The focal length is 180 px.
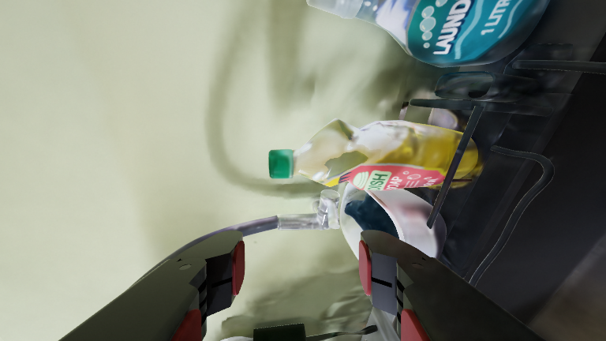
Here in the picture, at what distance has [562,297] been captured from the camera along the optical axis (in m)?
0.313

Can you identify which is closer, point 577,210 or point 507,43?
point 507,43

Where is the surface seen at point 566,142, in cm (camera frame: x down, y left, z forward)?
(-3.1, -29.5, 20.0)

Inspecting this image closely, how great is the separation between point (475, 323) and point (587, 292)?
1.572 ft

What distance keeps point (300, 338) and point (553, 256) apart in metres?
0.490

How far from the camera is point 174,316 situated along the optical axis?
0.226 ft

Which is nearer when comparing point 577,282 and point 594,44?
point 594,44

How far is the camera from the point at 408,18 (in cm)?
18.7

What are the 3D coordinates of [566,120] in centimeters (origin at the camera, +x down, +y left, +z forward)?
(-5.3, -28.1, 19.0)

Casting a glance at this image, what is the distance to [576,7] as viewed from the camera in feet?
0.574

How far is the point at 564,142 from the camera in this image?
20.0cm

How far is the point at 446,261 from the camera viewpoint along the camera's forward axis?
0.282m

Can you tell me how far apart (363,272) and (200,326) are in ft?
0.360

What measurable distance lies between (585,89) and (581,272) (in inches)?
12.85

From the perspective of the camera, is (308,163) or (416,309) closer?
(416,309)

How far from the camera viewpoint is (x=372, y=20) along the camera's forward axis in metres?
0.203

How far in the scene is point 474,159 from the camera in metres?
0.202
